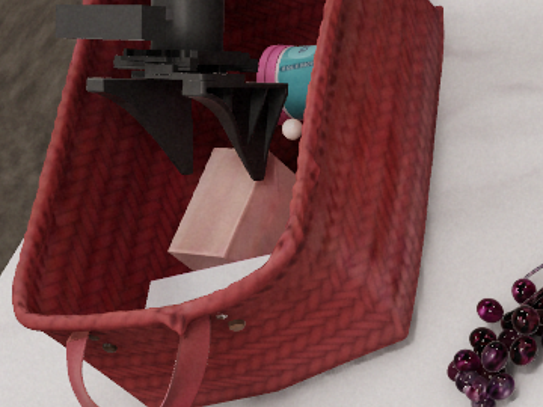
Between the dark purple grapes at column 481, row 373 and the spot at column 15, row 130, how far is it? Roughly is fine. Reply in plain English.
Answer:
approx 1.9 m
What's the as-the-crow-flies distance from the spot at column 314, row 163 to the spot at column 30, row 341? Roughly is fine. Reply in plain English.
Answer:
Straight line: 0.4 m.
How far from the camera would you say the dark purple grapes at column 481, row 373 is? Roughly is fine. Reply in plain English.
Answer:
Looks like 1.2 m.
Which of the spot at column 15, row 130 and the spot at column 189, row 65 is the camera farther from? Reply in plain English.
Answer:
The spot at column 15, row 130 is further.
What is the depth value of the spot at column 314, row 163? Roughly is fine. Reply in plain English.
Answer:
The depth is 1.2 m.
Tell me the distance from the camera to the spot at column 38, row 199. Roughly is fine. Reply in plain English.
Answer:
Approximately 1.3 m.
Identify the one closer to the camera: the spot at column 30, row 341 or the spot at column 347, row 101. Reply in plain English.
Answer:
The spot at column 347, row 101 is nearer the lens.
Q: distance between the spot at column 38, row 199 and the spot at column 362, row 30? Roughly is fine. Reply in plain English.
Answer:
My estimate is 0.3 m.
